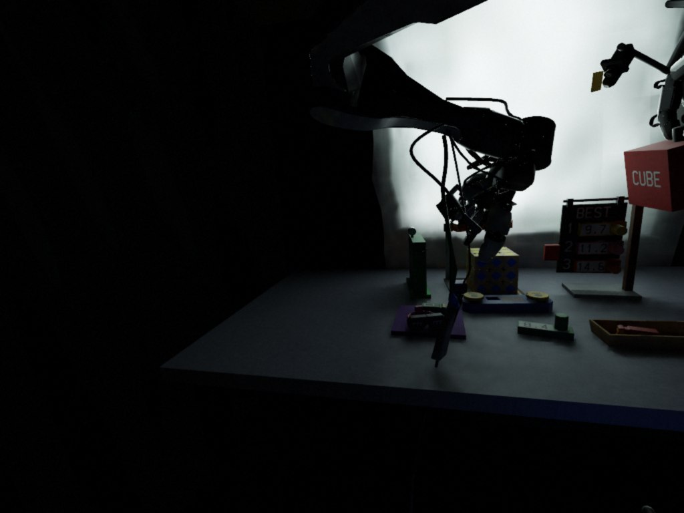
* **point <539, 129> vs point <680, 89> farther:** Point <680, 89>
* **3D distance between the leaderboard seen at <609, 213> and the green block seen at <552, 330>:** 313 mm
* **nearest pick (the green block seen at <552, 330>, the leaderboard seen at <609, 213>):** The green block
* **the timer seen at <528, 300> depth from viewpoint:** 609 mm
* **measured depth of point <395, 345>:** 519 mm
